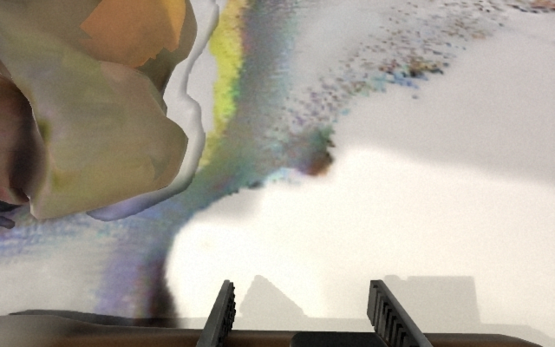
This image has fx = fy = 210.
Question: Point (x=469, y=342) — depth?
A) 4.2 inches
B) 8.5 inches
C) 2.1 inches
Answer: A) 4.2 inches

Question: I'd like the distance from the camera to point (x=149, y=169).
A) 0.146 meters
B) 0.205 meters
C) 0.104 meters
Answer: A) 0.146 meters

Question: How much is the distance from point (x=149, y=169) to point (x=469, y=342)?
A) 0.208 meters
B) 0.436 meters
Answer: A) 0.208 meters

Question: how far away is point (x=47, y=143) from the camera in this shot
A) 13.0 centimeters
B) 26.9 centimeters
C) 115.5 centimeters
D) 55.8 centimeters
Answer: A) 13.0 centimeters

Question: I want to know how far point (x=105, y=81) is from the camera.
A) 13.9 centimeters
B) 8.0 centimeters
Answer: A) 13.9 centimeters

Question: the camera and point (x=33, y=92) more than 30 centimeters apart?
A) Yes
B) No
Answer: B) No

